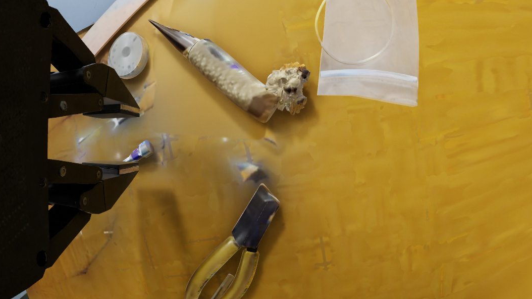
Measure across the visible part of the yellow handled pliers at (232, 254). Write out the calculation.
True span ≈ 3.1 cm
Endpoints: (219, 244), (255, 271)
Span in the image = sqrt((255 - 219)^2 + (271 - 244)^2) = 45 px
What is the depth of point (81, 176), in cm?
10.8
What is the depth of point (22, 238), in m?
0.064
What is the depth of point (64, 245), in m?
0.104
